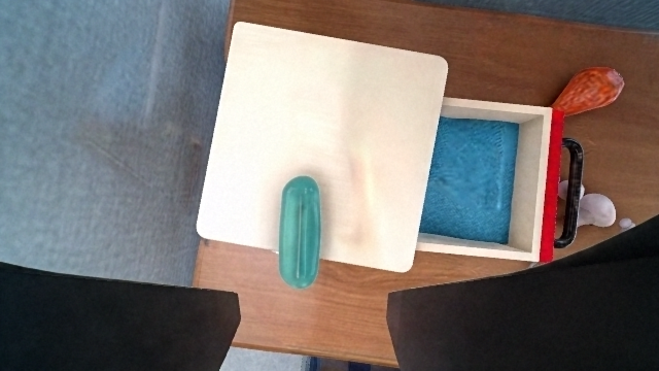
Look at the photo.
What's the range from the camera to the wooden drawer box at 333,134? 169mm
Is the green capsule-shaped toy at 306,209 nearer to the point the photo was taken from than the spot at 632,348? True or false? false
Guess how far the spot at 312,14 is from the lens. 273mm
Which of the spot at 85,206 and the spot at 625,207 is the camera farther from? the spot at 625,207
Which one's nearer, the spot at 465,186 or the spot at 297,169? the spot at 297,169
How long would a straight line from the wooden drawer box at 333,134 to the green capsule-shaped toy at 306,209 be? 57mm
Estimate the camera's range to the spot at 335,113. 169mm
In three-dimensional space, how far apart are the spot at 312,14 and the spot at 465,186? 235mm
